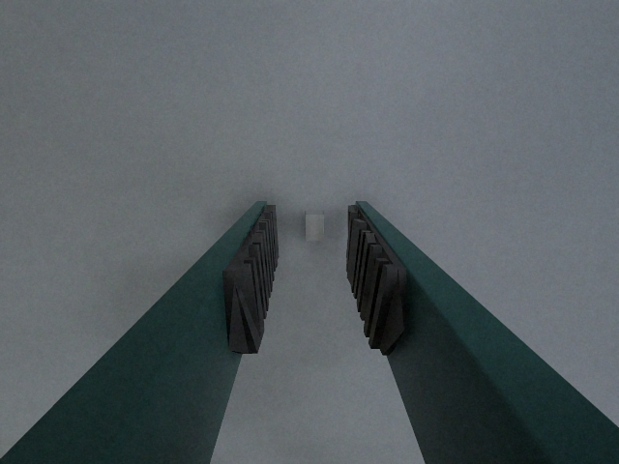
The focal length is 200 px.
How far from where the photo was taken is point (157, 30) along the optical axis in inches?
2.74

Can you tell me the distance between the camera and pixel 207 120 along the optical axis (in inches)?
3.20

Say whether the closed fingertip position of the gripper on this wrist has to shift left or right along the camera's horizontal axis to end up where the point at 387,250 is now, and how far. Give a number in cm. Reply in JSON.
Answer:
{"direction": "right", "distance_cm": 1.6}

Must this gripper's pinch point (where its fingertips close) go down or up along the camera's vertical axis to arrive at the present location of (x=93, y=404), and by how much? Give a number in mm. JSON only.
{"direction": "down", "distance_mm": 16}

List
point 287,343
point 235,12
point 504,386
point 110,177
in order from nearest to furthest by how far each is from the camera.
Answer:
point 504,386
point 235,12
point 110,177
point 287,343

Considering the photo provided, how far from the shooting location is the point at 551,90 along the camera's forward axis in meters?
0.079

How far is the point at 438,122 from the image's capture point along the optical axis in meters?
0.083

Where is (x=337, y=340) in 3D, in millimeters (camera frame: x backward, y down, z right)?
(-138, 74, 19)

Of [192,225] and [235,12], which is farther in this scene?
[192,225]

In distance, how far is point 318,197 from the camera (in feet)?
0.313

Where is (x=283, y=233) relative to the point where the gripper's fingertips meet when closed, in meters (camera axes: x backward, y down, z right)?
(-0.022, 0.001, -0.014)

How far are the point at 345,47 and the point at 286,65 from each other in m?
0.022

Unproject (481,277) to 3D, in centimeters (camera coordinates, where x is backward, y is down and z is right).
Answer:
(-11.7, 2.6, 9.9)

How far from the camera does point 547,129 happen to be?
0.084 m

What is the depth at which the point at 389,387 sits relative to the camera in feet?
0.534

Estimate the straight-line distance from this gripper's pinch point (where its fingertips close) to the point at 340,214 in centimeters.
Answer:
2.5

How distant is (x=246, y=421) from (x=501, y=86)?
28.2 centimetres

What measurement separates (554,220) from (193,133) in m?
0.175

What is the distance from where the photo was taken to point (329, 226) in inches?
4.01

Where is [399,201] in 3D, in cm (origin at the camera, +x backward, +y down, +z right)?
(-9.7, -1.5, 4.3)

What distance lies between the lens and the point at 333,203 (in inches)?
3.81

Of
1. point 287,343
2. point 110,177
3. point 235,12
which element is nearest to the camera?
point 235,12

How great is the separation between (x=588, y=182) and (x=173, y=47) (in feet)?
0.602

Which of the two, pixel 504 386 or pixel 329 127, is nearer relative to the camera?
pixel 504 386

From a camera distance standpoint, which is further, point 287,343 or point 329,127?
point 287,343

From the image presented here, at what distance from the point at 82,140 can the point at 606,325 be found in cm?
31.3
